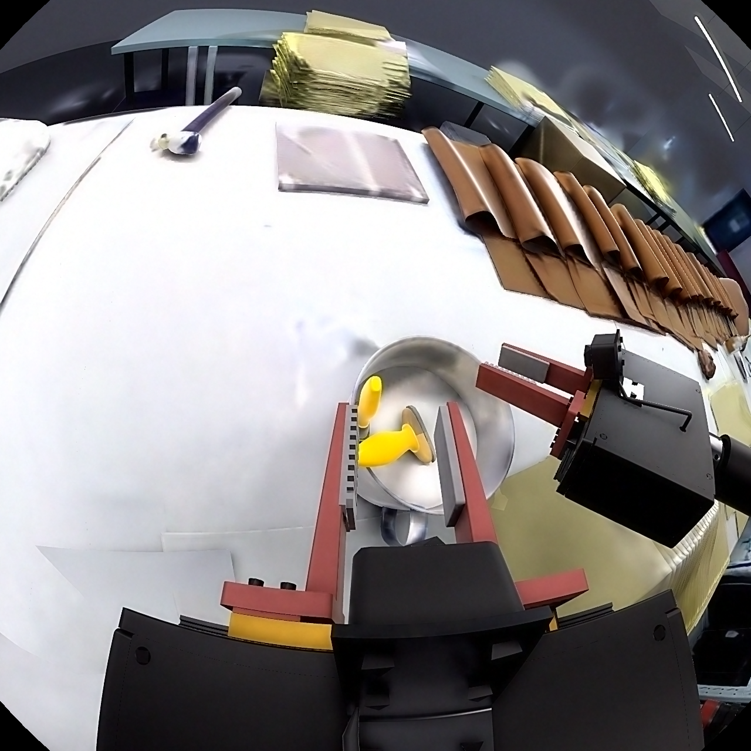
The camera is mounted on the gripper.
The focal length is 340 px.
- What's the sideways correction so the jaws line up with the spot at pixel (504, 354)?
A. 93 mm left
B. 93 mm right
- B.
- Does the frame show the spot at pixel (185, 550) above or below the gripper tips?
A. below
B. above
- A.
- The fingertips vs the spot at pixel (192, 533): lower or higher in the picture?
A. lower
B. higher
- B.
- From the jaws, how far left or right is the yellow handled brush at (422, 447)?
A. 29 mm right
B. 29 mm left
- A.
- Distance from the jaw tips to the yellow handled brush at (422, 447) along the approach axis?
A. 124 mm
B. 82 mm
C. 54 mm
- B.
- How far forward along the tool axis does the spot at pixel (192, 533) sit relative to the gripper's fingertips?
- 5 mm
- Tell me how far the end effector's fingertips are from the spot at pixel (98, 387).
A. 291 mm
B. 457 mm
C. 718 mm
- A.
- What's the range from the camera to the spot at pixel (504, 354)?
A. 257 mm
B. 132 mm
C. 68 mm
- A.
